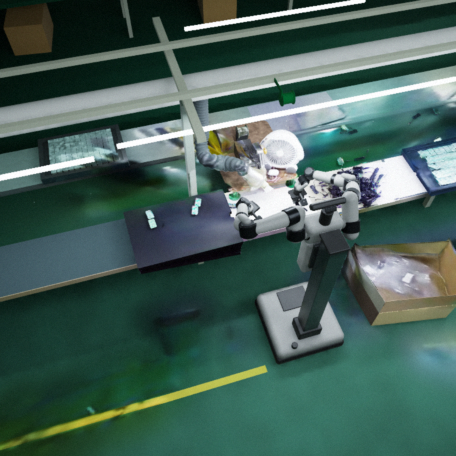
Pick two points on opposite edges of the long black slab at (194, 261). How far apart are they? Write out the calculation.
Physical size ≈ 60.0 cm
Edges: (140, 273), (241, 251)
Size in the image = sqrt((241 - 140)^2 + (273 - 251)^2) = 103 px
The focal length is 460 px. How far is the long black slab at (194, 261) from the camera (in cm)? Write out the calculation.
Distance = focal length * physical size / size in the image = 460 * 60.0 / 103 = 268.0 cm
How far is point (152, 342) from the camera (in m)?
3.18
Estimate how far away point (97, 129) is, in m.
3.29
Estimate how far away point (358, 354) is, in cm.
313.4
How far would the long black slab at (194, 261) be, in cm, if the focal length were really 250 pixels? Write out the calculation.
Distance = focal length * physical size / size in the image = 250 * 60.0 / 103 = 145.6 cm
